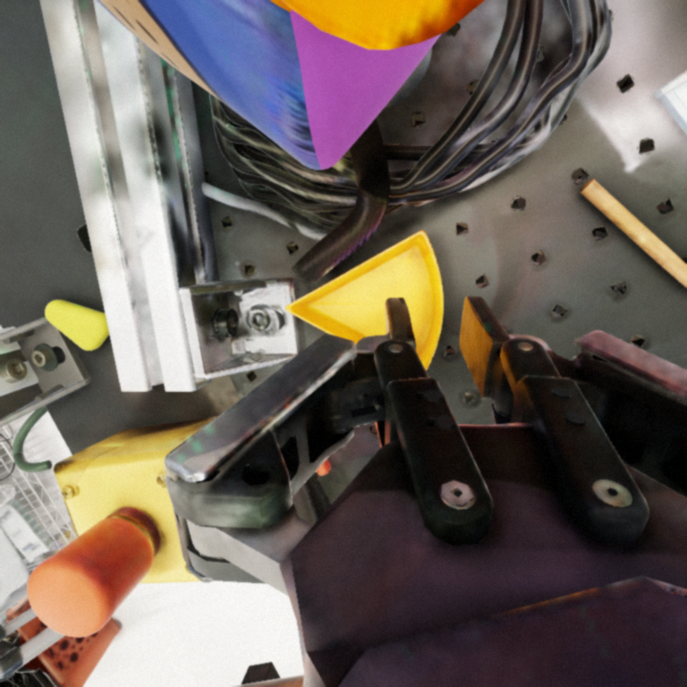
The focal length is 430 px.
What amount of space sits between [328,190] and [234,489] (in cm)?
12.8

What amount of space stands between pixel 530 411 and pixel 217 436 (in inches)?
2.68

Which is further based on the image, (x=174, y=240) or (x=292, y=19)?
(x=174, y=240)

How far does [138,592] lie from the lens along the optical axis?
1.30 m

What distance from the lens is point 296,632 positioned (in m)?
1.21

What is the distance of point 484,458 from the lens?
8.9 centimetres

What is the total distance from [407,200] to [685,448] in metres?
0.12

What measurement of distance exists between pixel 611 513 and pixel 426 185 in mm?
122

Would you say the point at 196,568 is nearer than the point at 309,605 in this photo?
No

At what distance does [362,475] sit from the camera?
89 millimetres

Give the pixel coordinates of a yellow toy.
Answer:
(81, 321)

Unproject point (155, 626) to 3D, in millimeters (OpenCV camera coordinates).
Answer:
(-571, 859, 1318)

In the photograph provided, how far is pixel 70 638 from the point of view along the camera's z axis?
1197mm

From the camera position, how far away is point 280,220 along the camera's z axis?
203mm

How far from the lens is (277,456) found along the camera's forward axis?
0.09 metres

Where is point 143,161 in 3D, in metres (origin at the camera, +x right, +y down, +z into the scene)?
(-0.081, -0.074, 0.176)

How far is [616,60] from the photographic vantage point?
168mm

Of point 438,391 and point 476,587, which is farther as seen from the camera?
point 438,391

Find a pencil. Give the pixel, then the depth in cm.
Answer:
(620,218), 17.5 cm
